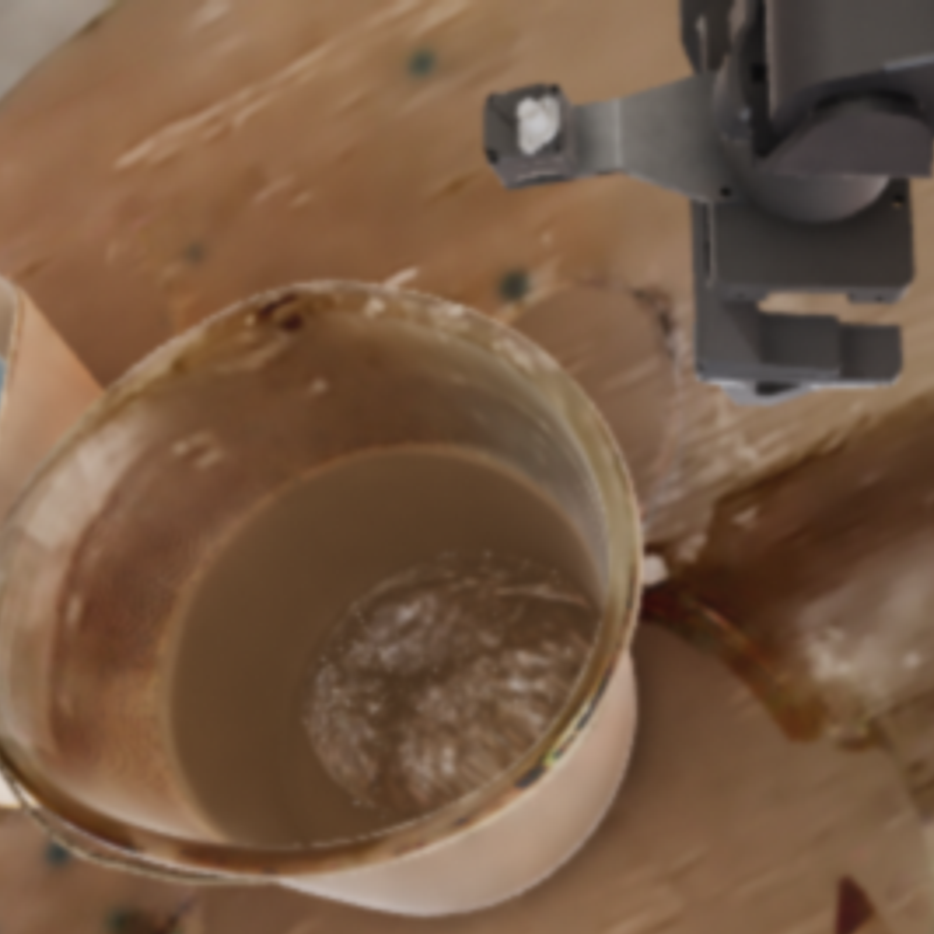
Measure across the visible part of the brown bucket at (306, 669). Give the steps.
Physical size ≈ 23.6 cm
Edge pixels: (257, 884), (339, 283)
Size in pixels = √((339 - 257)² + (884 - 283)²) = 607 px
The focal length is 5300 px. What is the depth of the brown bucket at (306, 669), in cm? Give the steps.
Depth = focal length · physical size / size in pixels = 5300 · 23.6 / 607 = 206.1 cm
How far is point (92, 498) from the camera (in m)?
2.06
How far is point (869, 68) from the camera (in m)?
1.61
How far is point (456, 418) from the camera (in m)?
2.04
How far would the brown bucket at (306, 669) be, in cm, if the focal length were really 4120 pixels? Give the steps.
Depth = focal length · physical size / size in pixels = 4120 · 23.6 / 607 = 160.2 cm
